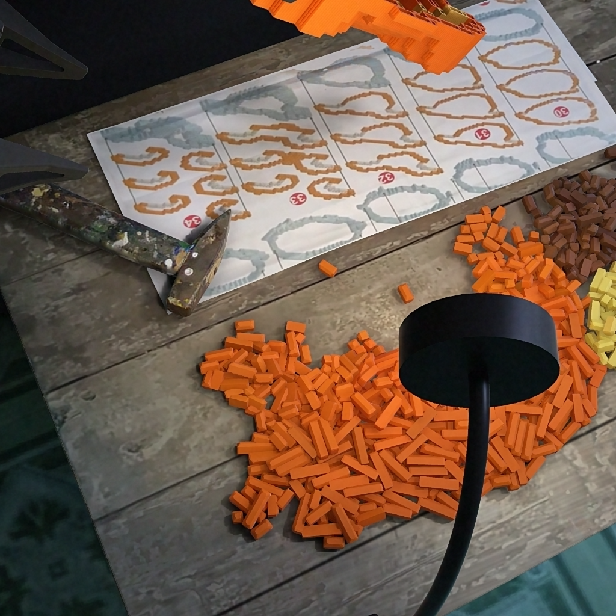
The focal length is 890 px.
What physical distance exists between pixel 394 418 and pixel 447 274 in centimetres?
13.9

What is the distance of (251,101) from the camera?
77.7cm

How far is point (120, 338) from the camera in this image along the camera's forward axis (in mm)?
677

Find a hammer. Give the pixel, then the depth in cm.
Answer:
[66, 212], 69.3 cm

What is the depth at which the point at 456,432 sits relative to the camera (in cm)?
65.1

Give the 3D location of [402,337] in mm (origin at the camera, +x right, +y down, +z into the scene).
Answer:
(36, 11, 337)

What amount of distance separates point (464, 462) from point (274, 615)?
17.3 centimetres

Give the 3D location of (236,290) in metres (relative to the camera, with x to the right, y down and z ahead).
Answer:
(-0.057, -0.014, 0.701)

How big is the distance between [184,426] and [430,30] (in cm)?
33.3

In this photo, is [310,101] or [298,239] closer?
[298,239]

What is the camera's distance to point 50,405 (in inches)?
25.63

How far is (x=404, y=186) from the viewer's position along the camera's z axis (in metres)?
0.751

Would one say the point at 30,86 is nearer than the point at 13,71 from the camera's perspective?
No

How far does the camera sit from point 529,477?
645 millimetres

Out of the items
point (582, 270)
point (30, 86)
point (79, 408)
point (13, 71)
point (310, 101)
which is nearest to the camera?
point (13, 71)

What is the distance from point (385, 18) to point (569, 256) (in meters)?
0.253

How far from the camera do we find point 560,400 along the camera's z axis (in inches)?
26.32

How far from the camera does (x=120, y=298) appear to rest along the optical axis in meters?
0.691
